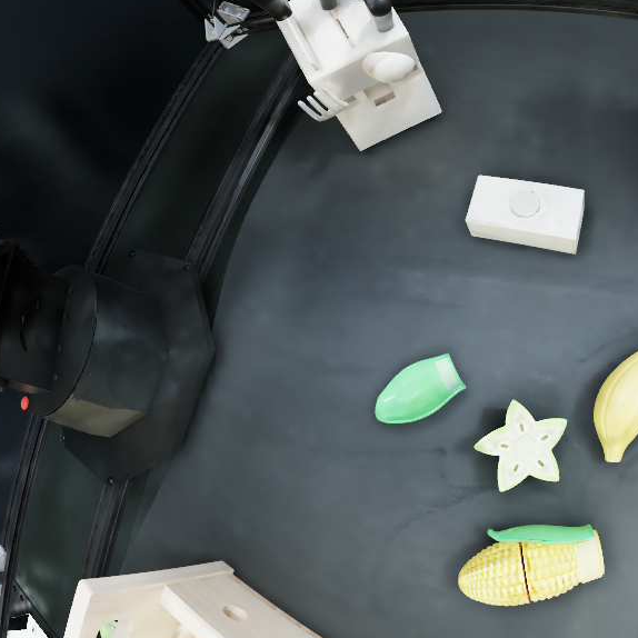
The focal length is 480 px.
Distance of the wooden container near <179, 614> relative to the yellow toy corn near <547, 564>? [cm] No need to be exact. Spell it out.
Twenty-one centimetres.
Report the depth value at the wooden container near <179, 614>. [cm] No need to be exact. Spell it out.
Twenty-four centimetres.
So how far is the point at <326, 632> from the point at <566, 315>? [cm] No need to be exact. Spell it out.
Twenty-five centimetres.
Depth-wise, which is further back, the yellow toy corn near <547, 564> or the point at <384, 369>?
The point at <384, 369>.
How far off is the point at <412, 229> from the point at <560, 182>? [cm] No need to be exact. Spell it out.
Eleven centimetres.
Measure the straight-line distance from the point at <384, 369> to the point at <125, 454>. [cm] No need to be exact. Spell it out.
Twenty-three centimetres.
